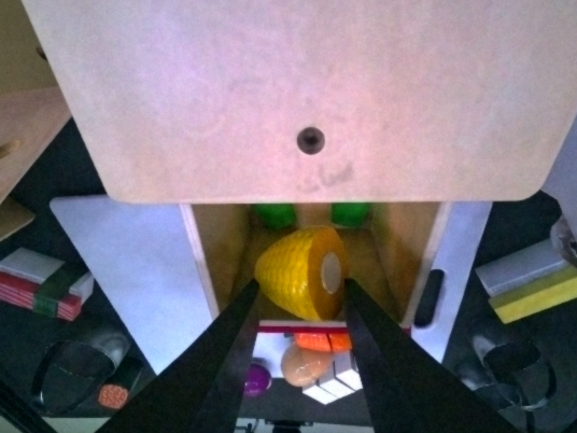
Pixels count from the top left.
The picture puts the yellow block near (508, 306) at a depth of 22 cm.
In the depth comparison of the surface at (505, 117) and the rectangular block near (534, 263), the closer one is the surface at (505, 117).
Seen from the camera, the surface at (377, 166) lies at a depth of 9 cm.
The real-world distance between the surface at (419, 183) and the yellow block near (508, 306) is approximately 21 cm.
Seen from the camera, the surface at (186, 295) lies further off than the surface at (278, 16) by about 22 cm.
